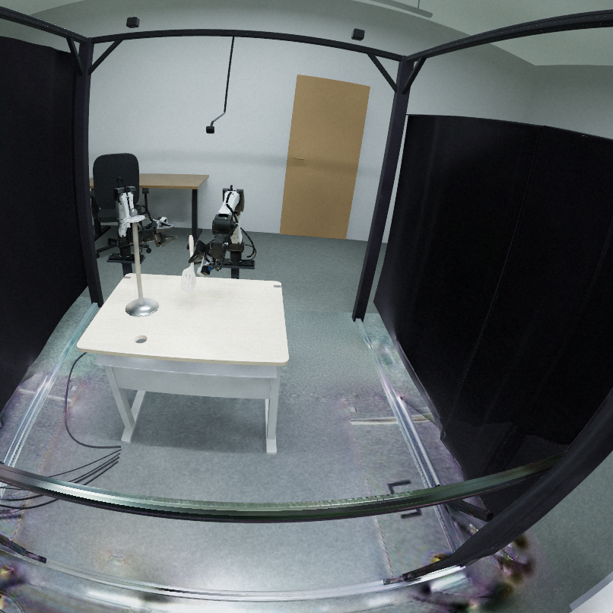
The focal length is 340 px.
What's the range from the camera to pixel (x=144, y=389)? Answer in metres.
1.37
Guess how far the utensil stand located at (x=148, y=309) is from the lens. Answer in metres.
1.30
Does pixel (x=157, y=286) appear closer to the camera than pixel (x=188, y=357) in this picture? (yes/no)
No
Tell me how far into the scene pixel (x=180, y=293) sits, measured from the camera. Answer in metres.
1.46
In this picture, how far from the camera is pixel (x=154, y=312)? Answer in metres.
1.30
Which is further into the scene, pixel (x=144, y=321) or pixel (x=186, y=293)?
pixel (x=186, y=293)
